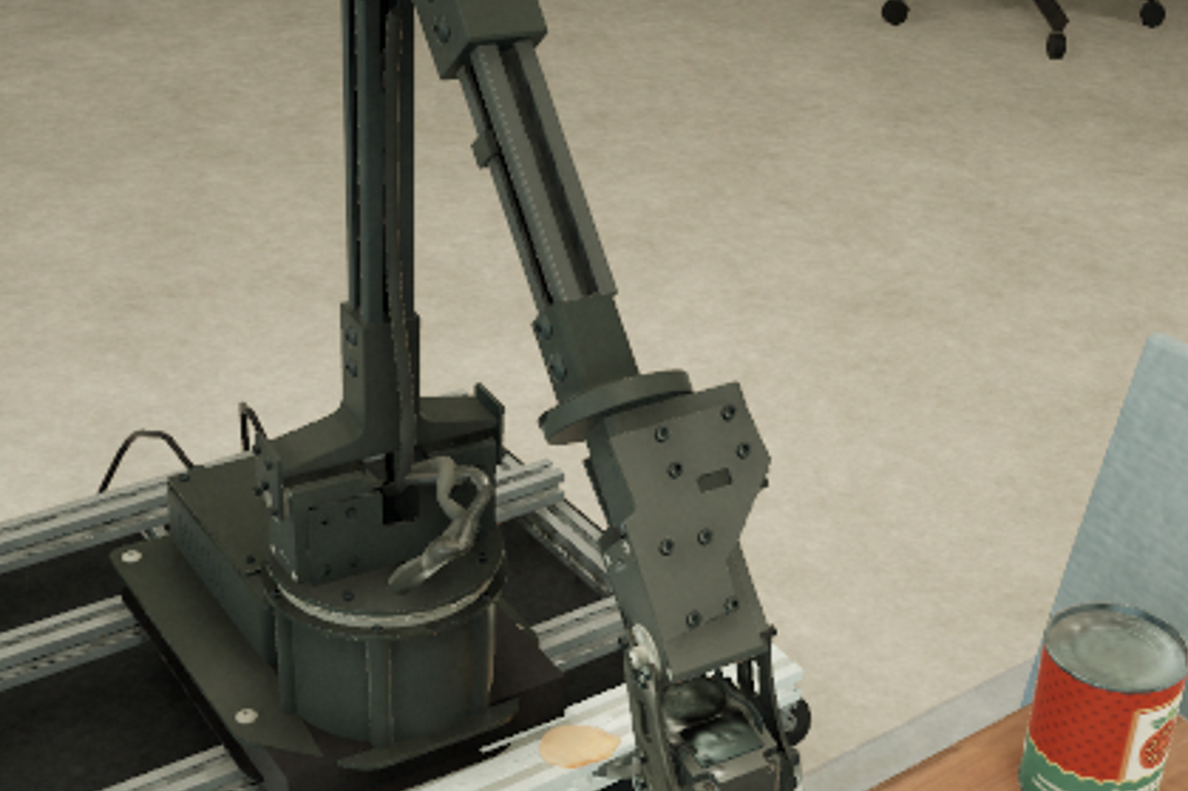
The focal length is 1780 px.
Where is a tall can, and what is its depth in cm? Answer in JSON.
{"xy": [1127, 653], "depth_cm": 77.0}
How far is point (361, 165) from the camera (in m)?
0.654
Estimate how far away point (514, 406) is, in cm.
238.1
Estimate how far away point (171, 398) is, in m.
2.339
